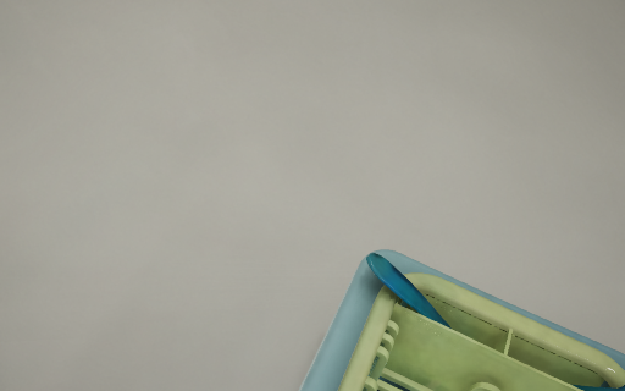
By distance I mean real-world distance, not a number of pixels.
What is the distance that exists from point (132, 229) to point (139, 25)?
0.716ft

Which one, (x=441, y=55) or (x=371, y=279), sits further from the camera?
(x=441, y=55)

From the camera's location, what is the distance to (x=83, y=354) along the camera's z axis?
45.1cm

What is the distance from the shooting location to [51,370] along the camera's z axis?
0.440 metres

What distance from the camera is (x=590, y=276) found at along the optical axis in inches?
22.80

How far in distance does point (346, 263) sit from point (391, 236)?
45 millimetres

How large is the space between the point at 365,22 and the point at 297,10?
65mm

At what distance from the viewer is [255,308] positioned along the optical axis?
49.7cm

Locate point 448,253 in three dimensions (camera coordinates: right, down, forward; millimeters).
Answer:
(98, 42, 564)

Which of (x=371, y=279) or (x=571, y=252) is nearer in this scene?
(x=371, y=279)

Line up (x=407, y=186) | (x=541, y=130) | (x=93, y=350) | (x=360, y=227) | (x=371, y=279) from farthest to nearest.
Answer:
(x=541, y=130) → (x=407, y=186) → (x=360, y=227) → (x=93, y=350) → (x=371, y=279)

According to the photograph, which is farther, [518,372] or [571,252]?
[571,252]

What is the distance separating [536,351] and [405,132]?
273 millimetres

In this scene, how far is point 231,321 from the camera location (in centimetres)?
48.7

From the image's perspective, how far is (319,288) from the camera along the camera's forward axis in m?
0.518

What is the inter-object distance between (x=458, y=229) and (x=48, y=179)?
294 millimetres

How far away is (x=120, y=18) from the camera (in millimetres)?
656

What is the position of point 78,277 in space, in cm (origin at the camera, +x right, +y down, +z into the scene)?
(-14.4, 5.1, 48.3)

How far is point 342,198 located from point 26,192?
0.219 meters

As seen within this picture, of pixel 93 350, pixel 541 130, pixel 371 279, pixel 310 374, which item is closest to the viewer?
pixel 310 374

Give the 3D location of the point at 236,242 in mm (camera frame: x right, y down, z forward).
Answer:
(-52, 32, 528)

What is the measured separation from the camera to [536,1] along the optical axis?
82.5 centimetres

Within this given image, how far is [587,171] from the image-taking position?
659 millimetres
